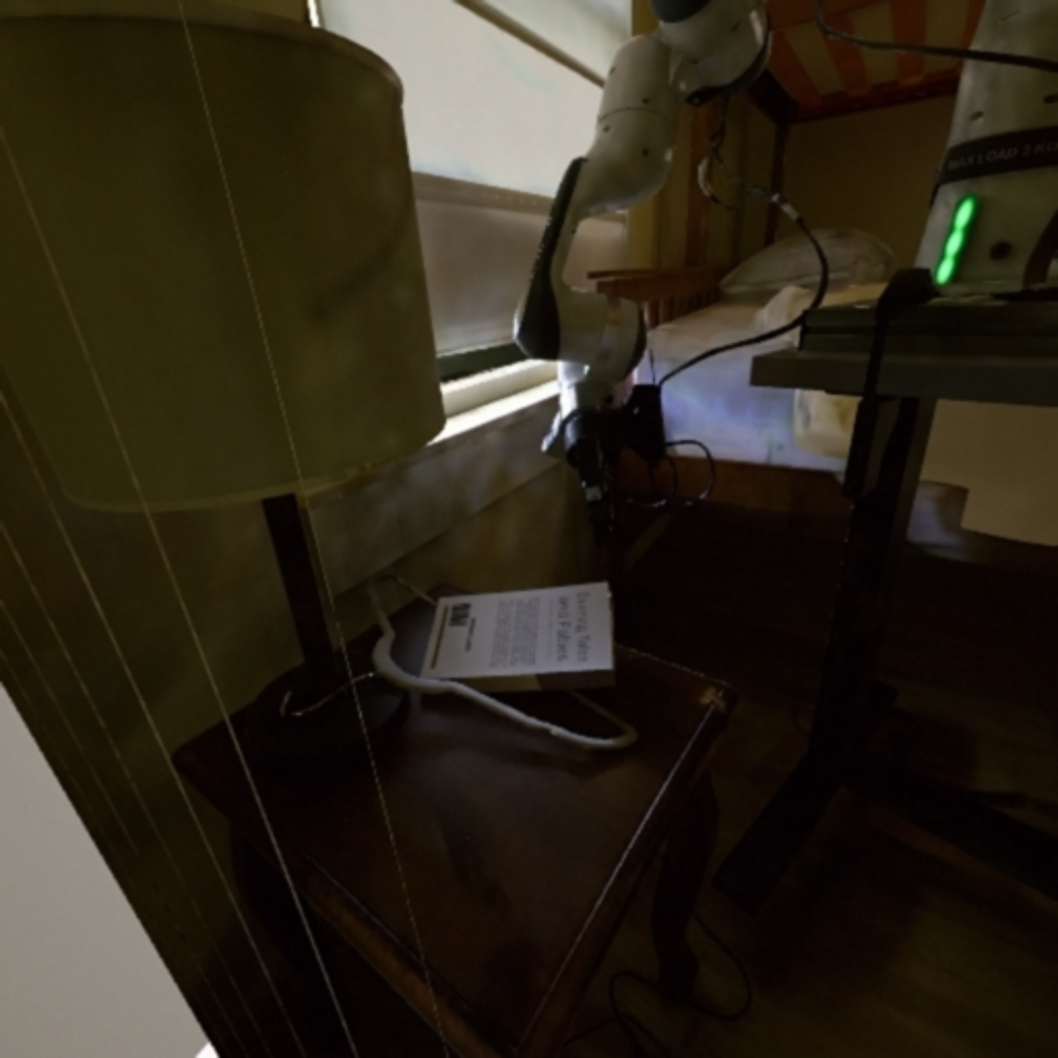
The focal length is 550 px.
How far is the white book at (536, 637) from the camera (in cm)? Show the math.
True size ≈ 19.8 cm
Edge pixels: (428, 643), (613, 634)
Size in the image = √((613 - 428)² + (643 - 634)²) = 185 px
Distance = focal length · true size / size in the image = 550 · 19.8 / 185 = 58.9 cm
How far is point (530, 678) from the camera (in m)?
0.538
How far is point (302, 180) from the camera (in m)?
0.274
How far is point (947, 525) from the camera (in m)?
0.953
